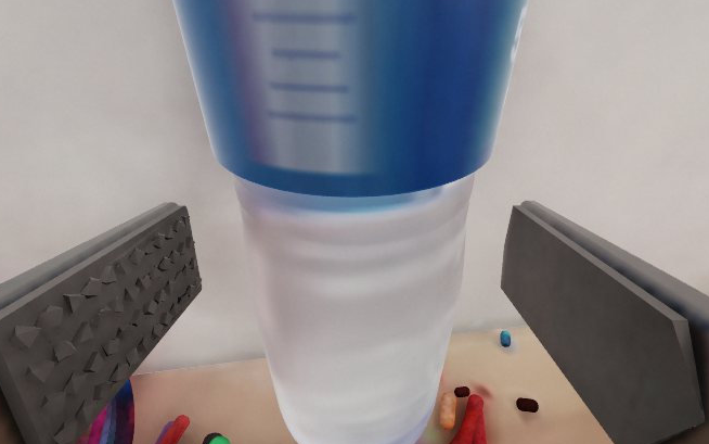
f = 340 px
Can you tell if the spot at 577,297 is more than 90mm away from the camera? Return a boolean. False
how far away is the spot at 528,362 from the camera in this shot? I'd say 155mm.
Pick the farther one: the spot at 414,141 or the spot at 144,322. I'd go with the spot at 144,322.
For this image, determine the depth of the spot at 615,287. Approximately 51mm.
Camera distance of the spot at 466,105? 52mm.
